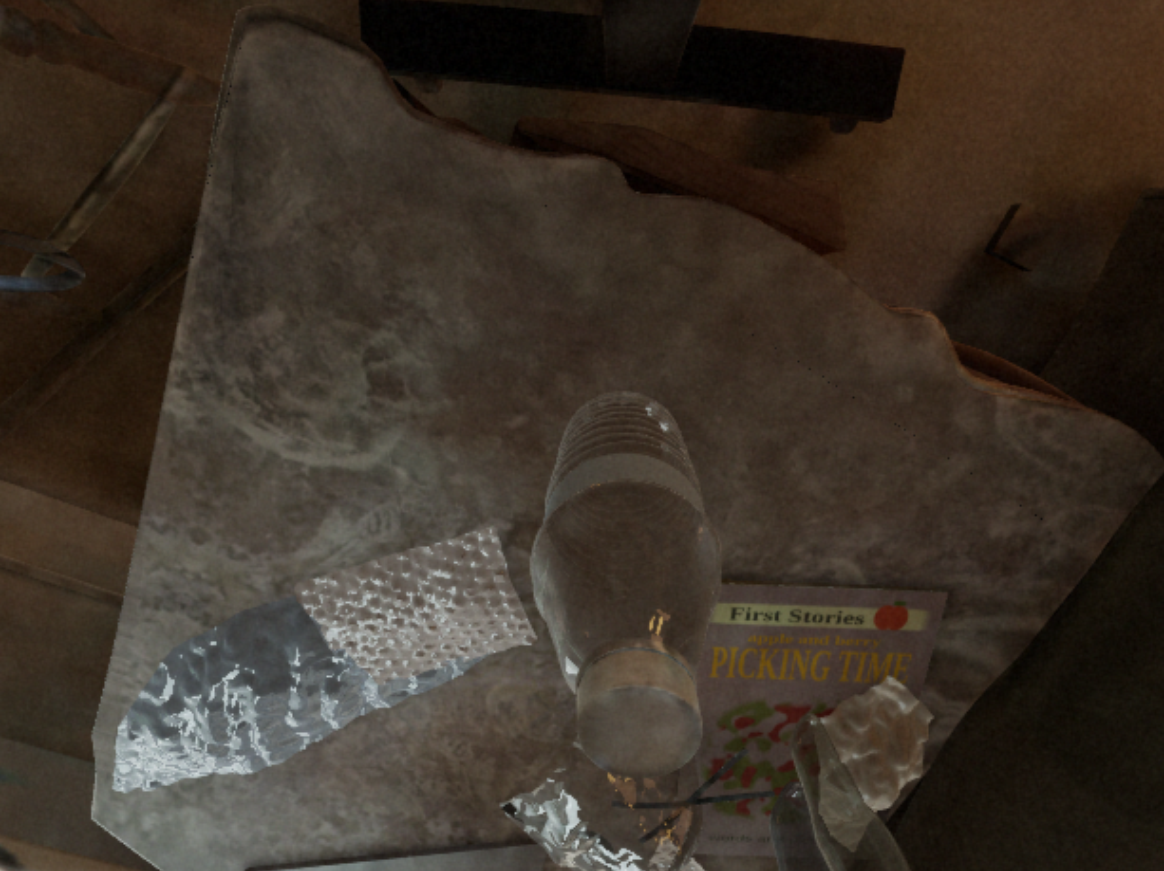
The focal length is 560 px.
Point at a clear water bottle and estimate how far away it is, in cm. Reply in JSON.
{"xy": [619, 534], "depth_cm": 16.2}
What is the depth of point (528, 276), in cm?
28.8
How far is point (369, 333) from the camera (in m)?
0.298
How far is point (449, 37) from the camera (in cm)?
63.6
